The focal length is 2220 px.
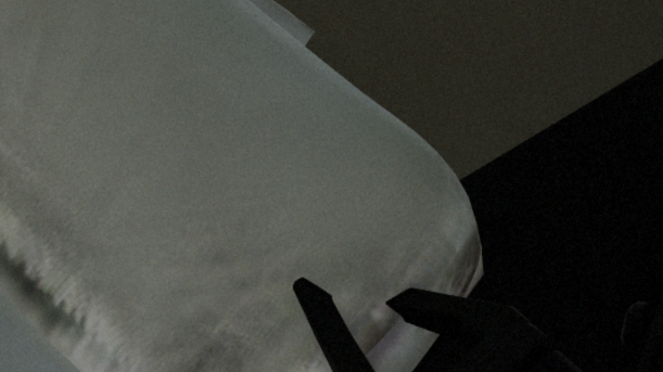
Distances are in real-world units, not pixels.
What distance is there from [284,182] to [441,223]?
60 millimetres

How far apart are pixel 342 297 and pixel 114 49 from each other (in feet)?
0.452

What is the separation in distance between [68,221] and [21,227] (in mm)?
18

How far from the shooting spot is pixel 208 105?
81.2cm

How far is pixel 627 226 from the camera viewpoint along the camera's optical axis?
5.857ft

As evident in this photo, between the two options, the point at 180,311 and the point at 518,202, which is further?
the point at 518,202

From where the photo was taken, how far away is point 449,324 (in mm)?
755

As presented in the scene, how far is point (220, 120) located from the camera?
80.9 cm

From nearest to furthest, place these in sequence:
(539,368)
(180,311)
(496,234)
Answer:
(539,368), (180,311), (496,234)

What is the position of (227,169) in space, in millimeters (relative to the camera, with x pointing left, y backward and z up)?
(38, -798, 6)

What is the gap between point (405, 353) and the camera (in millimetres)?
774

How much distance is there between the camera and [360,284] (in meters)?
0.765

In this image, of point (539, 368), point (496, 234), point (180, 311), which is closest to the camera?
point (539, 368)

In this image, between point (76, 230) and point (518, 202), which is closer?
point (76, 230)

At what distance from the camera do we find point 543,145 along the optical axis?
1.828 meters

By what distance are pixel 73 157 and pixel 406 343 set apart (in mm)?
142

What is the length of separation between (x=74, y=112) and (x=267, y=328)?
0.373ft

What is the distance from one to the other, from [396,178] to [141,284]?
0.098 m

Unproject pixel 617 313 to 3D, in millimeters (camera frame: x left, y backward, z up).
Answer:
(-225, -1739, -100)

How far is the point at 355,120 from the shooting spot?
80.1 cm

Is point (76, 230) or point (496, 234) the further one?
point (496, 234)

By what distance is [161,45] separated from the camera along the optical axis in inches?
32.59

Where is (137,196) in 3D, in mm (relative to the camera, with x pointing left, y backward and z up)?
(70, -799, -4)
